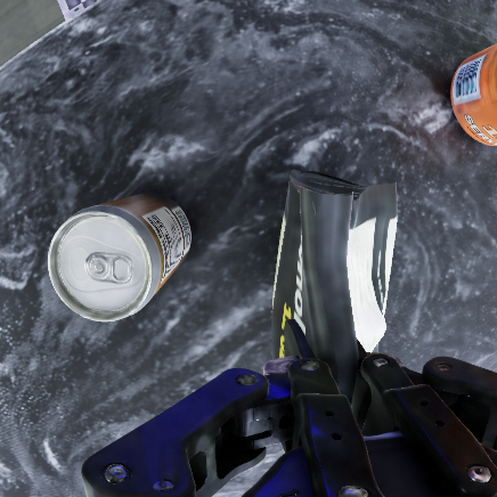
(1) Width of the small brown can seen at [140, 231] please. (Unit: inches) Answer in JSON.
Solution: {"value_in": 2.1}
(2) From where the camera stands, is the black packet seen at [323, 228] or the small brown can seen at [140, 231] closer? Answer in JSON.
Solution: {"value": "black packet"}
